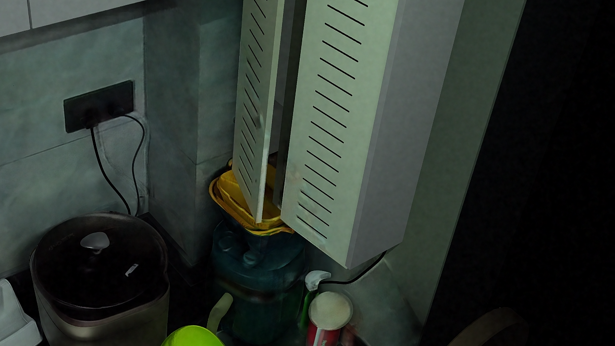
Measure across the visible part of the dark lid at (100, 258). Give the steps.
True size ≈ 29.2 cm
Endpoints: (37, 278), (162, 239)
Size in the image = sqrt((162 - 37)^2 + (278 - 239)^2) = 131 px
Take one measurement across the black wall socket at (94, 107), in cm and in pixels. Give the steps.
True size ≈ 17.3 cm
Endpoints: (64, 117), (133, 95)
Size in the image = sqrt((133 - 64)^2 + (117 - 95)^2) = 72 px
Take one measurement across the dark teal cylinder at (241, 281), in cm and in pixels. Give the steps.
True size ≈ 24.1 cm
Endpoints: (206, 276), (303, 292)
Size in the image = sqrt((303 - 206)^2 + (292 - 276)^2) = 98 px
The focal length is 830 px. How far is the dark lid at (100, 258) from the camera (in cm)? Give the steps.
Depth = focal length * true size / size in the image = 830 * 29.2 / 131 = 185.0 cm
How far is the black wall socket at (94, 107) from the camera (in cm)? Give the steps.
Depth = focal length * true size / size in the image = 830 * 17.3 / 72 = 199.4 cm
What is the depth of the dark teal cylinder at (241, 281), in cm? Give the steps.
Depth = focal length * true size / size in the image = 830 * 24.1 / 98 = 204.1 cm
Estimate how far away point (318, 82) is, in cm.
151.3
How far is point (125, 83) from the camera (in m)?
1.931
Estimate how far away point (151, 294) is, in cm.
181.0
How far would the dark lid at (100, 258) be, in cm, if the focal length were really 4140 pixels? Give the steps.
Depth = focal length * true size / size in the image = 4140 * 29.2 / 131 = 922.8 cm
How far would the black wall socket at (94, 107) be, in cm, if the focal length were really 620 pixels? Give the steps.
Depth = focal length * true size / size in the image = 620 * 17.3 / 72 = 149.0 cm
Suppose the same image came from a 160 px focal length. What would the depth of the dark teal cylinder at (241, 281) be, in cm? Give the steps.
Depth = focal length * true size / size in the image = 160 * 24.1 / 98 = 39.3 cm
